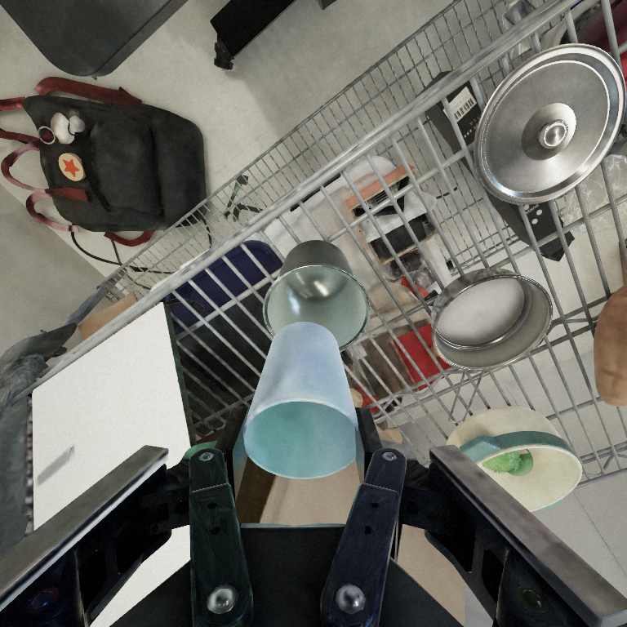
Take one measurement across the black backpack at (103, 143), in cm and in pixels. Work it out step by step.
True size ≈ 33.6 cm
Endpoints: (90, 230), (112, 88)
Size in the image = √((112 - 90)² + (230 - 88)²) = 144 px
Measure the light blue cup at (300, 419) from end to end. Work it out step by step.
True size ≈ 7.9 cm
Endpoints: (296, 479), (309, 321)
Size in the image = √((309 - 296)² + (479 - 321)²) = 159 px
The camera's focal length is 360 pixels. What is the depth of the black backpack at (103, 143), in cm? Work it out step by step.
Distance = focal length · true size / size in the image = 360 · 33.6 / 144 = 84.0 cm
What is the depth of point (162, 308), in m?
0.314
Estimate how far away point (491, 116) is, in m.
0.242
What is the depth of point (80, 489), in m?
0.308
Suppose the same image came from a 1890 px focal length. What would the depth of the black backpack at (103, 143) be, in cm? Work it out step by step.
Distance = focal length · true size / size in the image = 1890 · 33.6 / 144 = 441.0 cm
